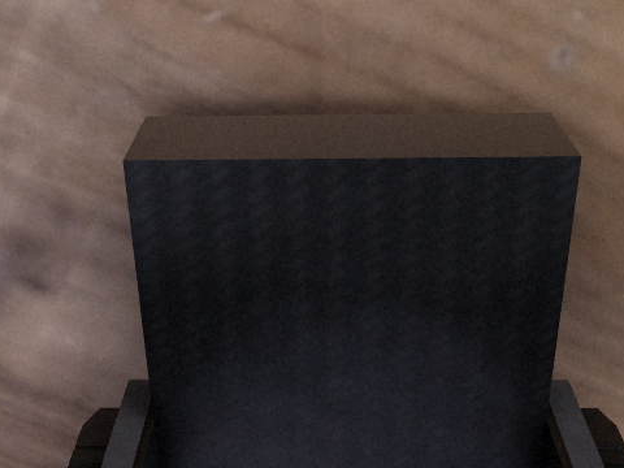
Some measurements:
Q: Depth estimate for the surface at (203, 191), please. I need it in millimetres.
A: 131 millimetres
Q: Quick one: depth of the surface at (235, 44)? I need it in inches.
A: 6.9 inches
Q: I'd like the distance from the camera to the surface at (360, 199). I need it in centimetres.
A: 13.1 centimetres
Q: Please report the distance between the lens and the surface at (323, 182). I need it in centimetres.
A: 13.0 centimetres
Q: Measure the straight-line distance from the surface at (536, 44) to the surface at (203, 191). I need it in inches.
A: 3.2 inches
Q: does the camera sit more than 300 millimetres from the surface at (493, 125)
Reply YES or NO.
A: NO
